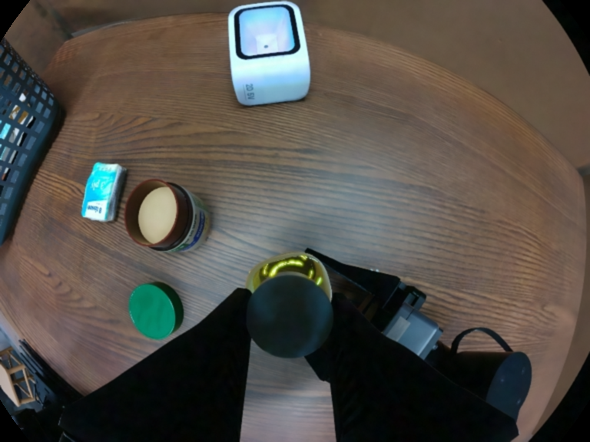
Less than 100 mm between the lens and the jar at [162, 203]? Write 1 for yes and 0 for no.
0

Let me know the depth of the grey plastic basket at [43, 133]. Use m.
About 0.232 m.

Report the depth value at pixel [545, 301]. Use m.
About 0.257 m.

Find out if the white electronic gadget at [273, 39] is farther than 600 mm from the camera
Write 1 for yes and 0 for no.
0

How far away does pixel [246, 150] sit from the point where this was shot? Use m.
About 0.272 m.

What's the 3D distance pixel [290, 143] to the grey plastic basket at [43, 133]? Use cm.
About 45.3 cm.

